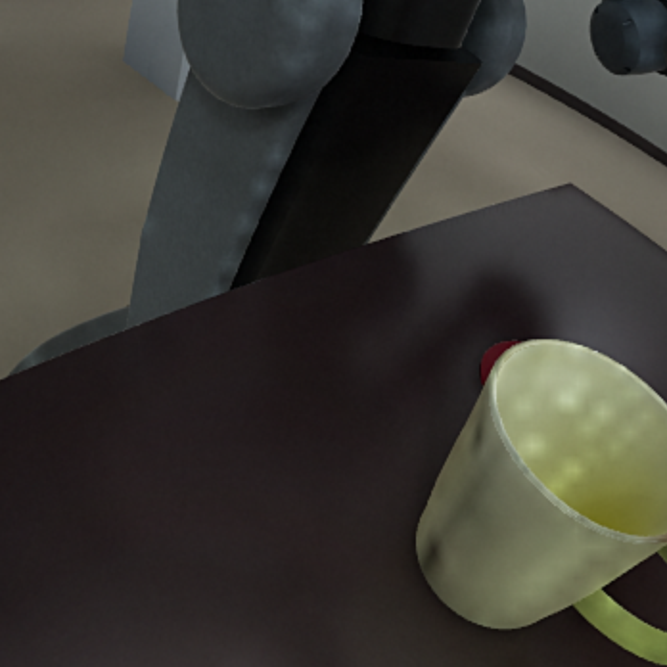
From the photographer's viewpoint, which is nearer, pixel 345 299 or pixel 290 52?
pixel 290 52

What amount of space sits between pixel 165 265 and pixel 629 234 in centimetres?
49.6

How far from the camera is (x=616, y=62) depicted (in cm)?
55.5

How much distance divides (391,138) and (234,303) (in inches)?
8.05

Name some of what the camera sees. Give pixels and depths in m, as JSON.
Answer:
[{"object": "pale yellow cup", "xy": [545, 518], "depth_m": 0.170}]

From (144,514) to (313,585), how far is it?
2.92 inches

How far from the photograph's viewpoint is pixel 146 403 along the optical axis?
273mm

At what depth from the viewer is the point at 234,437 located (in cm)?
27.2

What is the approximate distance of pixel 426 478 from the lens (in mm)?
283

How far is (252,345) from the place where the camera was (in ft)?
1.052

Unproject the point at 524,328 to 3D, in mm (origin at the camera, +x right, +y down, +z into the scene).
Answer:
(133, -4, 405)

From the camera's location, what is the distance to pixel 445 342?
1.209 ft

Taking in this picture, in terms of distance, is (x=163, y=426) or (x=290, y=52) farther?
(x=290, y=52)

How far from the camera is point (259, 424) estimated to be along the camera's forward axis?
0.282 meters

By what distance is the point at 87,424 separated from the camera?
254 mm

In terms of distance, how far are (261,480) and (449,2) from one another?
0.331 metres

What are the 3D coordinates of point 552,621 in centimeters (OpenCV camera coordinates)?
(9.8, 13.0, 23.6)

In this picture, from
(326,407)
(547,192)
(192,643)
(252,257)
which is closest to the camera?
(192,643)
